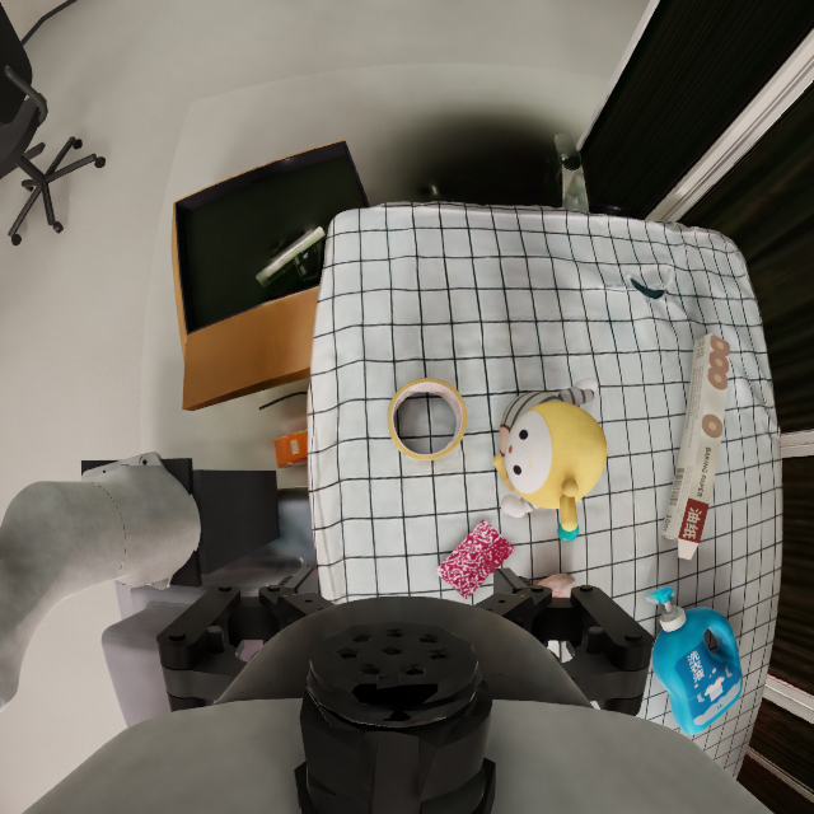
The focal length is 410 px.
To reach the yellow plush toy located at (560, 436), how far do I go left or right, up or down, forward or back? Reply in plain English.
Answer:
In the tool frame, the yellow plush toy located at (560, 436) is offset from the fingertips by 13.5 cm right, 8.2 cm up and 14.4 cm forward.
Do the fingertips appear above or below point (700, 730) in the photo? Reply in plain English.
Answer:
The fingertips appear above point (700, 730) in the photo.
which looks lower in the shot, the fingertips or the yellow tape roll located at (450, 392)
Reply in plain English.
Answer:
The fingertips are lower in the shot.
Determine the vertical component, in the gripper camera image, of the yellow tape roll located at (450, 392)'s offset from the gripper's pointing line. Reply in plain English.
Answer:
The tool-frame vertical offset from the gripper line to the yellow tape roll located at (450, 392) comes out to 13.7 cm up.
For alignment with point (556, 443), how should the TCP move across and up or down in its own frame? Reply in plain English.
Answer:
Aiming the tool tip at point (556, 443) without moving forward requires 13.1 cm right and 7.6 cm up.
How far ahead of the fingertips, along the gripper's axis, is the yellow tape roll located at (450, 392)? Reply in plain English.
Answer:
Along where the gripper points, the separation between its tips and the yellow tape roll located at (450, 392) is 23.9 cm.
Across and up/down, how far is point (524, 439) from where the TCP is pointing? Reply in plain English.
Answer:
Getting the TCP in line with point (524, 439) takes 10.7 cm right and 8.1 cm up.
